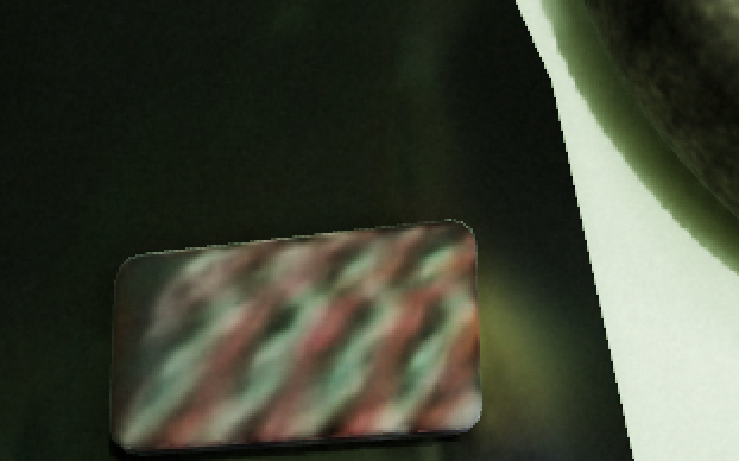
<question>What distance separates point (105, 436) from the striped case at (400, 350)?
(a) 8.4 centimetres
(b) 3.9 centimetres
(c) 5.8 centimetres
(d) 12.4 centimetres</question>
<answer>a</answer>
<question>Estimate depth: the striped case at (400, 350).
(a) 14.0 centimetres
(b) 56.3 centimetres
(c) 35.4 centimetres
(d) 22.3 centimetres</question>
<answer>d</answer>
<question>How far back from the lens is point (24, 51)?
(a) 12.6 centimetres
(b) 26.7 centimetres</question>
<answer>b</answer>
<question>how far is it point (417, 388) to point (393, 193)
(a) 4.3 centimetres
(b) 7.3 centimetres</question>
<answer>b</answer>
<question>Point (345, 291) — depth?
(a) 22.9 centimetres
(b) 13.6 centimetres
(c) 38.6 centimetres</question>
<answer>a</answer>
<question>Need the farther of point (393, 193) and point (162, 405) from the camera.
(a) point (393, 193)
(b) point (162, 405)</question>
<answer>a</answer>
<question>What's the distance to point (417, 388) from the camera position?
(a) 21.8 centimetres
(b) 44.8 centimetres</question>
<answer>a</answer>
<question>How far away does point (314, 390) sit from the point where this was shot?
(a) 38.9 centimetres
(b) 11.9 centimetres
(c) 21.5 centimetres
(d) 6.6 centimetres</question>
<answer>c</answer>
